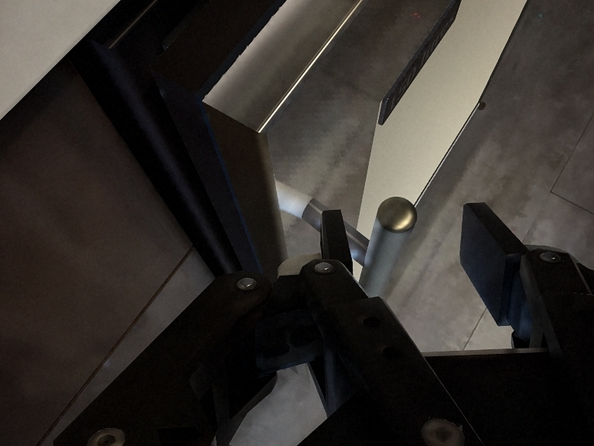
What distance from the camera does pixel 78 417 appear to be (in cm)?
8.1

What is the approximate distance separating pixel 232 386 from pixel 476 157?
100.1 centimetres

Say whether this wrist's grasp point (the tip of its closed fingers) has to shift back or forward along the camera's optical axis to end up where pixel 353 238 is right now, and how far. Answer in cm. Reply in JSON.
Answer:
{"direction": "forward", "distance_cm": 2.8}

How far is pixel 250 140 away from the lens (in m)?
0.13

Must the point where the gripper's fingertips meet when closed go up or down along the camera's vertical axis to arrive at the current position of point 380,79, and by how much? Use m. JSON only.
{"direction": "up", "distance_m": 0.059}

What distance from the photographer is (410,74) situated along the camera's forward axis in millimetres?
252

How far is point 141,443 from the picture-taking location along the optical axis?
7.5 cm

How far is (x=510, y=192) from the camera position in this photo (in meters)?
1.00

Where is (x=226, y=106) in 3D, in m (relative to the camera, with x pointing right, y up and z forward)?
(-0.018, 0.029, 0.130)

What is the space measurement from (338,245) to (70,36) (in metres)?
0.08

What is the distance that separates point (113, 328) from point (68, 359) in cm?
2.5

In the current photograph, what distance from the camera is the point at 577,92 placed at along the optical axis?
1.08 meters

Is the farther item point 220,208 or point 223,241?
point 223,241

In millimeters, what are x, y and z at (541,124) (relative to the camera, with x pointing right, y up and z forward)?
(496, 200, 1055)

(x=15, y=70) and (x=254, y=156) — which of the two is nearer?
(x=15, y=70)

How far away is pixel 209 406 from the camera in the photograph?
10.1 cm

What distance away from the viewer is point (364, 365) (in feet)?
0.27

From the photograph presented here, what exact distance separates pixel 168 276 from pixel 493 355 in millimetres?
200

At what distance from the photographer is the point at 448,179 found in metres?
1.02

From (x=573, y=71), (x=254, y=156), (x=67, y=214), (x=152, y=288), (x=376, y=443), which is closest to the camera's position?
(x=376, y=443)

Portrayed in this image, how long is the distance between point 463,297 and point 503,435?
901 mm

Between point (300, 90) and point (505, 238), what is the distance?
0.216 feet

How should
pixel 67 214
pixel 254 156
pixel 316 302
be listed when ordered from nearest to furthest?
pixel 316 302 → pixel 254 156 → pixel 67 214

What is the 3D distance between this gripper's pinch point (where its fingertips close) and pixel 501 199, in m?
0.91

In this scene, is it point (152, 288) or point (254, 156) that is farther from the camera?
point (152, 288)

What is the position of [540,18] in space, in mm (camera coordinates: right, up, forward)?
(541, 455, 1155)

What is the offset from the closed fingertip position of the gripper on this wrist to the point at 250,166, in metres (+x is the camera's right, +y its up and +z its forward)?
(-0.046, 0.020, -0.019)
